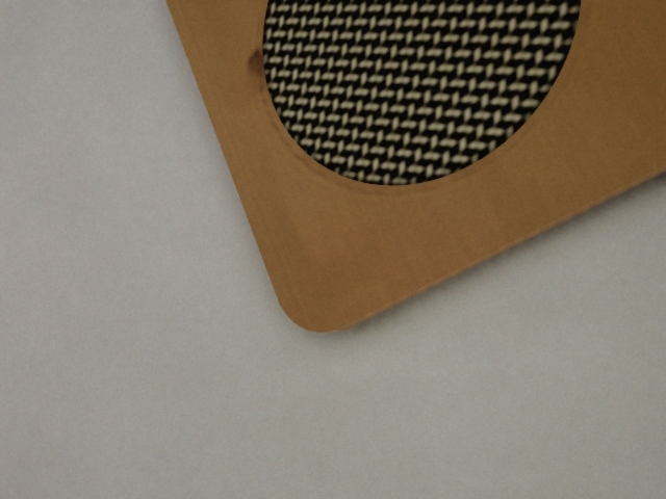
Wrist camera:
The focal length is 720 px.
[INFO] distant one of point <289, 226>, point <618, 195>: point <289, 226>
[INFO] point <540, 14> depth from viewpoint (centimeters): 19
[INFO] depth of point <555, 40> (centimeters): 19
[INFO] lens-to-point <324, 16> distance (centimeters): 22
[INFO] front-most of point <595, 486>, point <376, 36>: point <595, 486>
